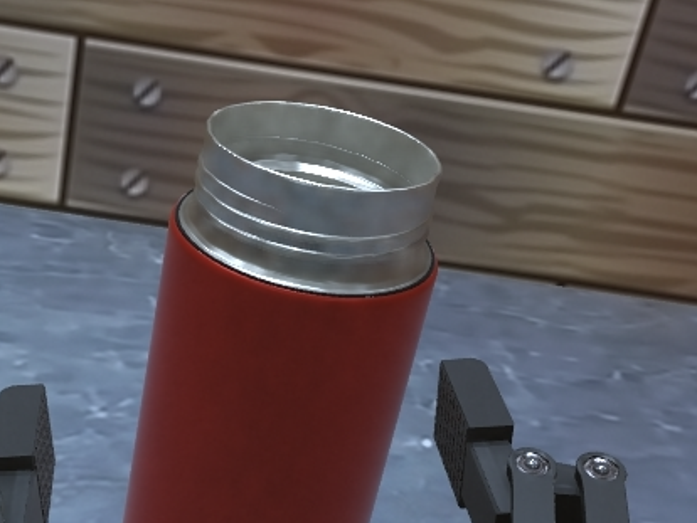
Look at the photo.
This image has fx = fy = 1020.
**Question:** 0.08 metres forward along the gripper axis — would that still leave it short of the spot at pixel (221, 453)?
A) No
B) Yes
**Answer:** A

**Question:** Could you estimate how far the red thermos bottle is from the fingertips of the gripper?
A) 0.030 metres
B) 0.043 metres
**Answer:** B

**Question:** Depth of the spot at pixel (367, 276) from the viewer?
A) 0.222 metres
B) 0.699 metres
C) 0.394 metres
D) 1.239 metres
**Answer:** A

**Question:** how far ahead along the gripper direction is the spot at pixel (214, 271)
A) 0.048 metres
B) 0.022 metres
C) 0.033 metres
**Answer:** A

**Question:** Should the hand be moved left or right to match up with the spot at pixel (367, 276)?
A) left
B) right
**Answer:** B

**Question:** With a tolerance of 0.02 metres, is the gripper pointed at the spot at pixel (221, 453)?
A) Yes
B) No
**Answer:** B

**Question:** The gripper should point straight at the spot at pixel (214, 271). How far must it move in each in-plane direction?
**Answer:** left by 0.003 metres, up by 0.000 metres

